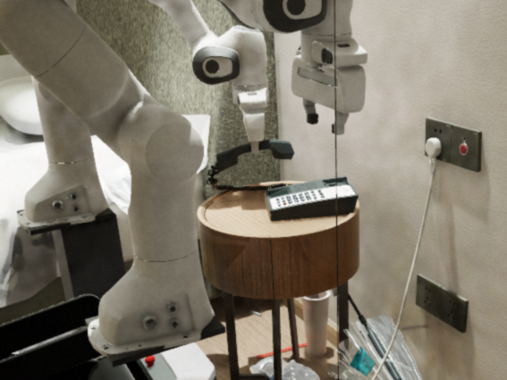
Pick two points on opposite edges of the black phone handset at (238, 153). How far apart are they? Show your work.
Physical span ≈ 9.2 cm
Edge pixels: (217, 163), (251, 149)
Apparent span = √((251 − 217)² + (163 − 149)²) = 37 px
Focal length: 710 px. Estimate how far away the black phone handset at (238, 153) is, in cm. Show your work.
Distance = focal length × physical span / apparent span = 710 × 9.2 / 37 = 176.5 cm
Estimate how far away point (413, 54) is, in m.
1.558
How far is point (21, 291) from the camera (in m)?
1.941
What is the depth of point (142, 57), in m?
2.609
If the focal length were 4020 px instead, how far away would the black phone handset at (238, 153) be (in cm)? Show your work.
Distance = focal length × physical span / apparent span = 4020 × 9.2 / 37 = 999.6 cm
